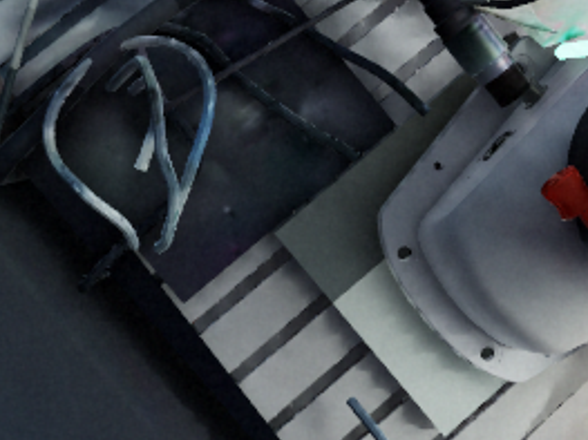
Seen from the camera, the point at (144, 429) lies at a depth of 49.6 centimeters.
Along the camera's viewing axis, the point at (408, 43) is 58.2 centimeters out.
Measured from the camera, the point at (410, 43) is 58.2 centimeters away.
